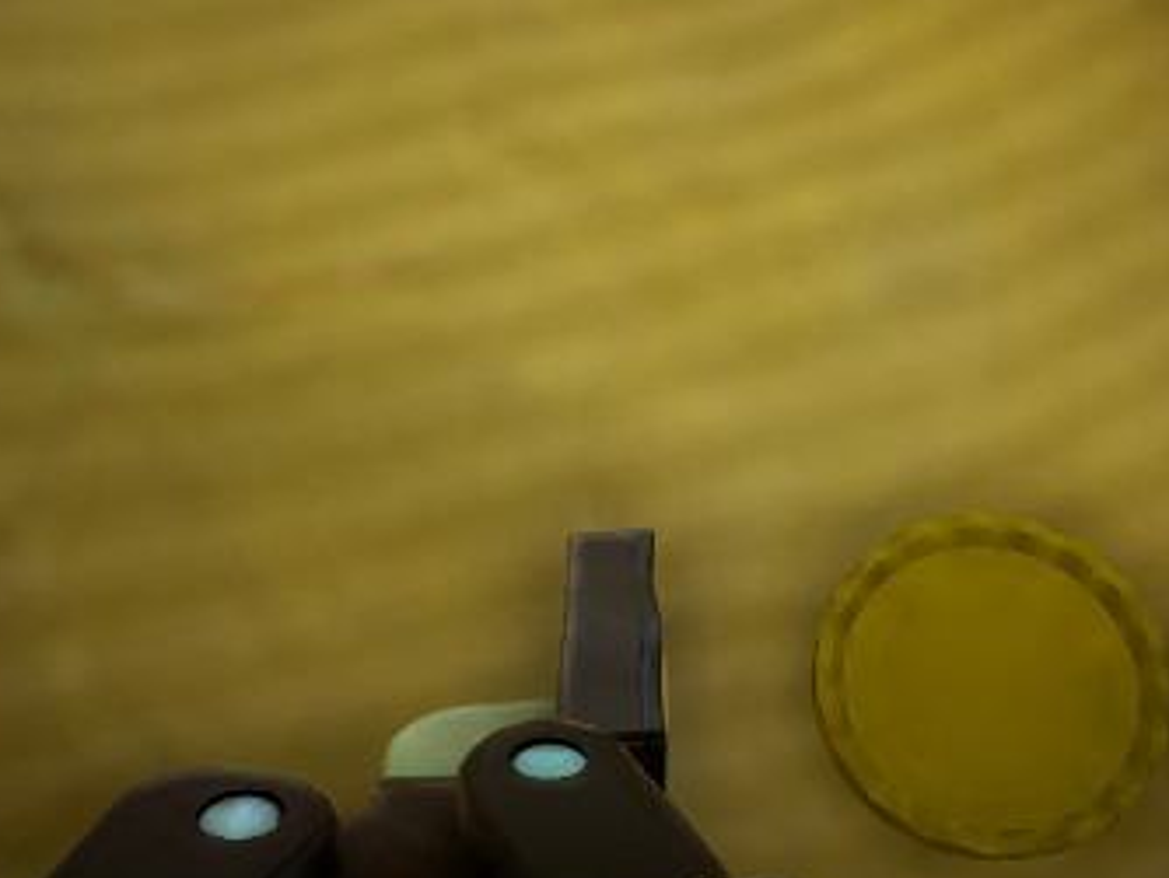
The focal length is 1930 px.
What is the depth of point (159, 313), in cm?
17.0
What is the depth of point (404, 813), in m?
0.124
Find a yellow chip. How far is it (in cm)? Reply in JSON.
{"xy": [988, 739], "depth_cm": 17.0}
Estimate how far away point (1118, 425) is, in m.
0.185
